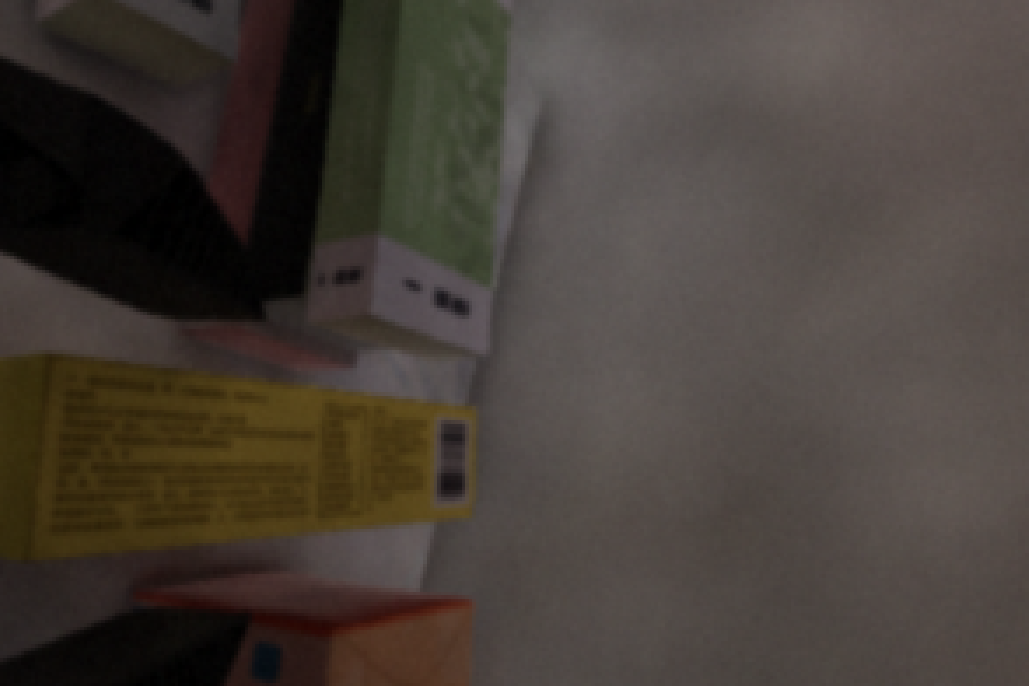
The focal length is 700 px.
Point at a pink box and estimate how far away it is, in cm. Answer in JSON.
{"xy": [236, 155], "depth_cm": 29.6}
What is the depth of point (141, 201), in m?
0.124
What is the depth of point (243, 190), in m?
0.287
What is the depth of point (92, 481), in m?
0.149
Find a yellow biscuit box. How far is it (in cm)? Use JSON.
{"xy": [288, 456], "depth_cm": 19.3}
